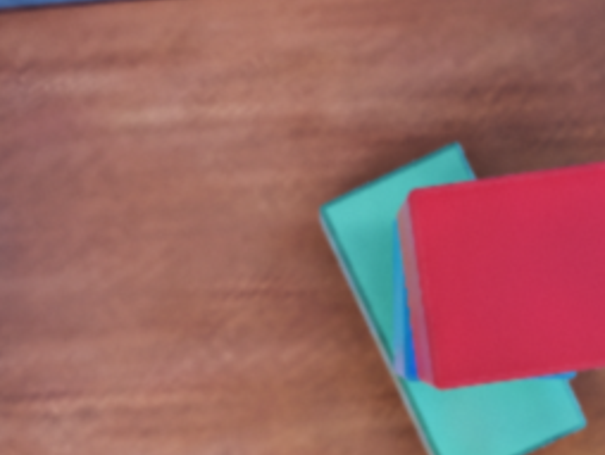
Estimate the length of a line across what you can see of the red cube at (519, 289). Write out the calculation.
True size ≈ 2.9 cm
Opposite edges: (504, 176), (532, 376)
Apparent size = √((532 − 504)² + (376 − 176)²) = 202 px
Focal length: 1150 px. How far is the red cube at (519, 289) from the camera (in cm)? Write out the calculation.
Distance from the camera = focal length × true size ÷ apparent size = 1150 × 2.9 ÷ 202 = 16.5 cm
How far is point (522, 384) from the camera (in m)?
0.222
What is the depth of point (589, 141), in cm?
24.9
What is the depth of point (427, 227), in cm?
16.3
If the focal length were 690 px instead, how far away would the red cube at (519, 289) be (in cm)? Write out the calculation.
Distance from the camera = focal length × true size ÷ apparent size = 690 × 2.9 ÷ 202 = 9.9 cm
